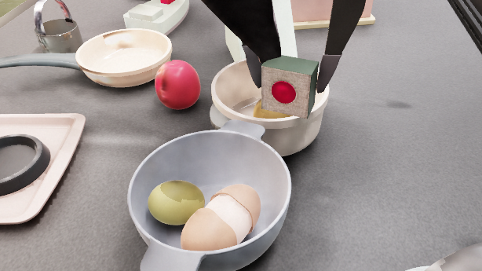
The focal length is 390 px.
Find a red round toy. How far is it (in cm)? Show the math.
Location: (177, 78)
Endpoints: (174, 59), (181, 109)
Span in pixels = sqrt((181 - 174)**2 + (109 - 59)**2) = 50 px
Physical span ~ 5.4 cm
Distance from the camera = focal length * physical span / span in pixels = 390 * 5.4 / 50 = 42.1 cm
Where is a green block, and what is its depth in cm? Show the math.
Location: (294, 74)
Endpoints: (284, 113), (291, 56)
Span in pixels = sqrt((291 - 284)**2 + (113 - 56)**2) = 57 px
Physical span ~ 4.2 cm
Distance from the camera = focal length * physical span / span in pixels = 390 * 4.2 / 57 = 28.7 cm
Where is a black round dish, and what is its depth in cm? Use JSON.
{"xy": [1, 173], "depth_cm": 35.9}
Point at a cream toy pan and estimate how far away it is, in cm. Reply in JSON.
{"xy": [137, 46], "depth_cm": 54.4}
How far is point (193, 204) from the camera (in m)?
0.306
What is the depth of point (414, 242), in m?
0.317
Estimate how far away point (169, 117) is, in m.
0.439
